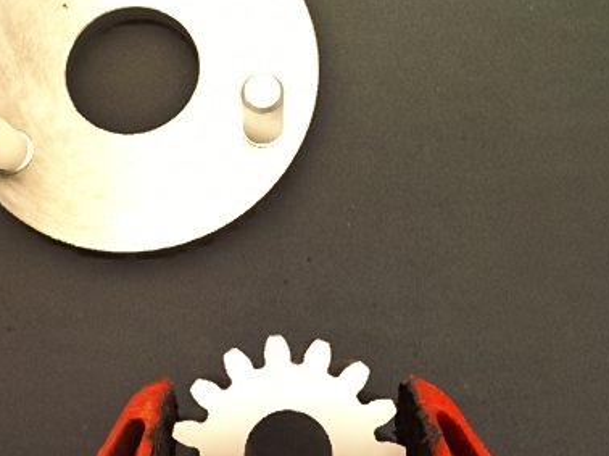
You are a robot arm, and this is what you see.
Query: How far apart are the fingertips and the silver round plate at pixel x=232, y=8?
(a) 15.5 centimeters
(b) 2.9 centimeters
(c) 8.8 centimeters
(d) 5.0 centimeters
Result: (a)
